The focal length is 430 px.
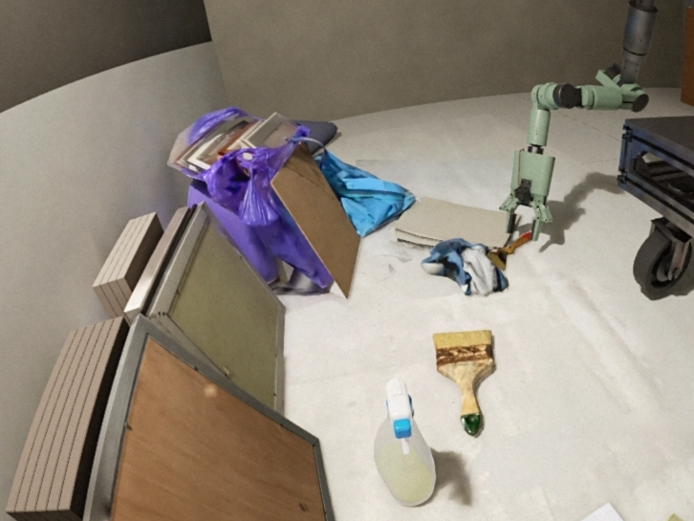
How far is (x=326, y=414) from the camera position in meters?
0.69

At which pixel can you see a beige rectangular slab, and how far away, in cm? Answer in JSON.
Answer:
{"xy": [491, 230], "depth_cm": 106.7}

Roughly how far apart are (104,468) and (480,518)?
46.6 cm

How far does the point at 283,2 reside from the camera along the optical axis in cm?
195.6

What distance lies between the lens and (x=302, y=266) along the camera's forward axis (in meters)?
0.91

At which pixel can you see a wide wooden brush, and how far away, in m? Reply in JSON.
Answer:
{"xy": [464, 354], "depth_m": 0.722}

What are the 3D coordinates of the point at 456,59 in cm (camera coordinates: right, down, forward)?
(60.9, -117.6, 224.8)

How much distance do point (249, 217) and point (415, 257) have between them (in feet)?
1.46

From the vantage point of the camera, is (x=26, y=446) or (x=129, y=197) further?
(x=129, y=197)

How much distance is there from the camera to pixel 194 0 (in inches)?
64.52

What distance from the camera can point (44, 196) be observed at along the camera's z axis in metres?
0.45

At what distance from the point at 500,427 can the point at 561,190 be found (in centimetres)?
90.2

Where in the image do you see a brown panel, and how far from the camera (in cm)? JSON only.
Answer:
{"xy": [324, 229], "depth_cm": 96.5}

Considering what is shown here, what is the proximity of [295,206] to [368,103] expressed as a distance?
1.66m

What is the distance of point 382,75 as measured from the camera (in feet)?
7.38

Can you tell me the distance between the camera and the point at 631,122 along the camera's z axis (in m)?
0.62

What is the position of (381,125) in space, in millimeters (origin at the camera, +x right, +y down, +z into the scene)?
(168, -683, 2091)

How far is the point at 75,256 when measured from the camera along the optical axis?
1.648ft

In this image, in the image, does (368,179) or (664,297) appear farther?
(368,179)

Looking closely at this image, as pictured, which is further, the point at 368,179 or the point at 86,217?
the point at 368,179
